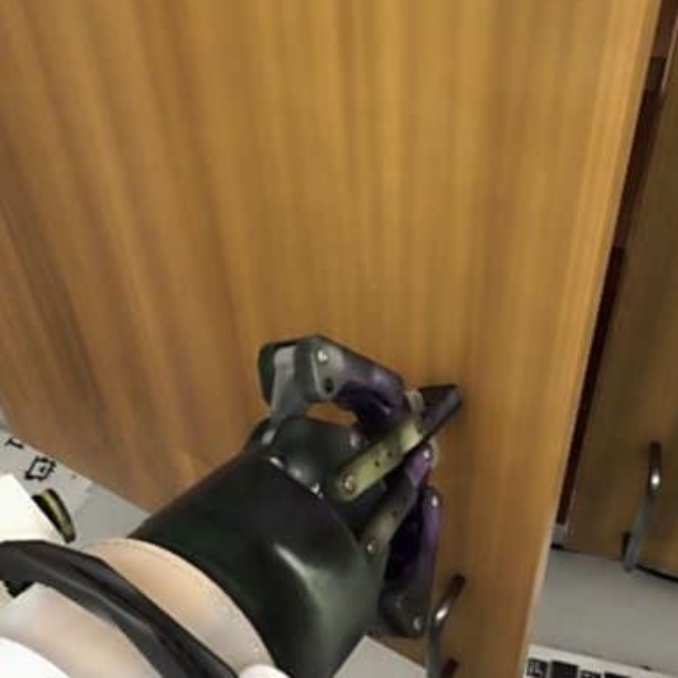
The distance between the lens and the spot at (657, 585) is 1178 mm.
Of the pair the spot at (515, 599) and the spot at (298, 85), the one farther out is the spot at (515, 599).
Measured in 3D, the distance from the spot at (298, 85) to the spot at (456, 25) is 75 mm.
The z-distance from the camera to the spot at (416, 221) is 343 mm.
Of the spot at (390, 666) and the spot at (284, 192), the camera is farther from the spot at (390, 666).
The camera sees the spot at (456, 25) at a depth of 278 mm.
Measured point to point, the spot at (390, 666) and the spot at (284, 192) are 886 mm apart.
